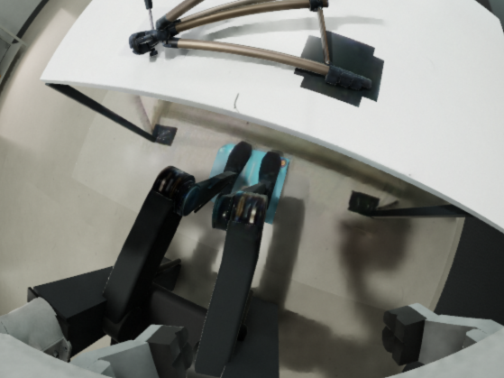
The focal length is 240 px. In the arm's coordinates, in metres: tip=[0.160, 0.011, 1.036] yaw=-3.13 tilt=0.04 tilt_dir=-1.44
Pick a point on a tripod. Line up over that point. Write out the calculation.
Tripod: pixel (241, 7)
Spot straight below the gripper: (276, 230)
Offset right in the picture ≈ -0.029 m
Offset up in the picture ≈ 0.388 m
Picture right, in the arm's axes = (cos(yaw), sin(yaw)) = (cos(-3.13), sin(-3.13)) = (-1.000, -0.012)
Picture up, in the arm's axes = (-sin(yaw), cos(yaw)) = (0.012, -1.000)
Move = offset right * picture right + offset up * picture up = -0.029 * (-1.000, -0.012) + 0.388 * (0.012, -1.000) = (0.034, -0.388) m
Goal = tip + move = (0.160, 0.011) + (0.034, -0.388) = (0.194, -0.377) m
Distance to move = sqrt(0.034^2 + (-0.388)^2) = 0.389 m
Already lined up (within 0.02 m)? 0.389 >= 0.02, so no
